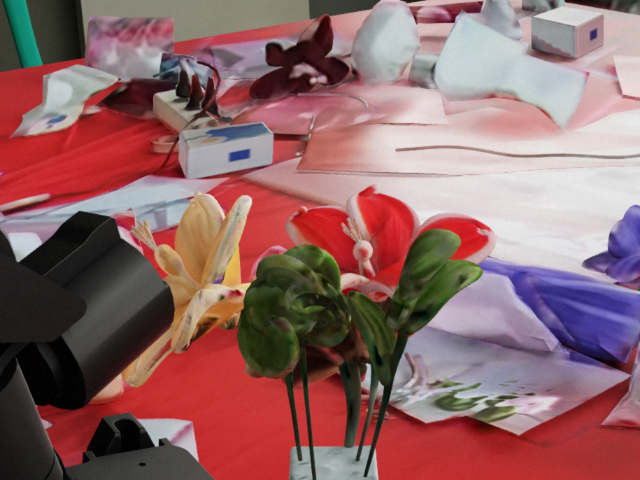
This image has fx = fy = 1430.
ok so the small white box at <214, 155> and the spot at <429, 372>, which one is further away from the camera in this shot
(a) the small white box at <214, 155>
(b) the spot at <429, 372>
(a) the small white box at <214, 155>
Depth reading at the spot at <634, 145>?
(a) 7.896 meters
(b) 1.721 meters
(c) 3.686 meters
(b) 1.721 meters
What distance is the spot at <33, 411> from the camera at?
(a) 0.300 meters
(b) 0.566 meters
(b) 0.566 meters
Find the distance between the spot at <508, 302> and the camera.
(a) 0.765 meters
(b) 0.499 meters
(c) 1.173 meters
(c) 1.173 meters
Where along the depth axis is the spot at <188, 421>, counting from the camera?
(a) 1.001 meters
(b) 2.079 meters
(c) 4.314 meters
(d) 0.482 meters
(a) 1.001 meters
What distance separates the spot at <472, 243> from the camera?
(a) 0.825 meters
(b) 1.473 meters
(a) 0.825 meters
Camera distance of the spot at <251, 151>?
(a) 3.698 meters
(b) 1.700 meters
(b) 1.700 meters
